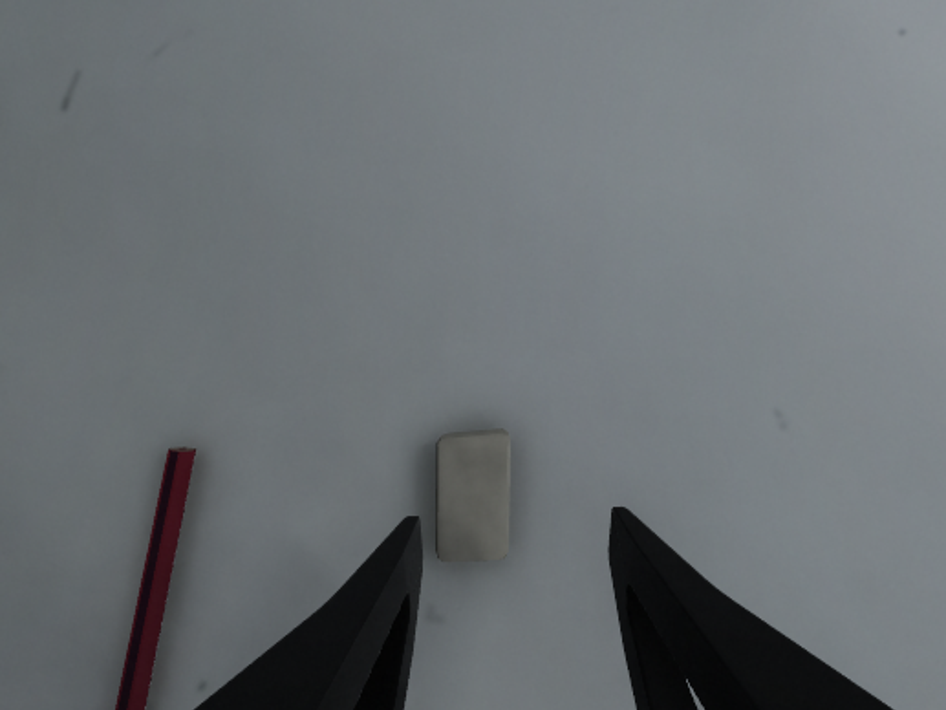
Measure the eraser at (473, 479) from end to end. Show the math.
True size ≈ 3.8 cm
Endpoints: (473, 430), (473, 561)
Size in pixels = 561 - 430 = 131 px
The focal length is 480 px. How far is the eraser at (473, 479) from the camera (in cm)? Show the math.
Distance from the camera = focal length · true size / size in pixels = 480 · 3.8 / 131 = 13.9 cm
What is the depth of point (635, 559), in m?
0.085
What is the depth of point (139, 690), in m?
0.142
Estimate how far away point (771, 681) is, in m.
0.052
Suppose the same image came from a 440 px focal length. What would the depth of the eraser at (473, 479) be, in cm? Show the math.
Distance from the camera = focal length · true size / size in pixels = 440 · 3.8 / 131 = 12.8 cm
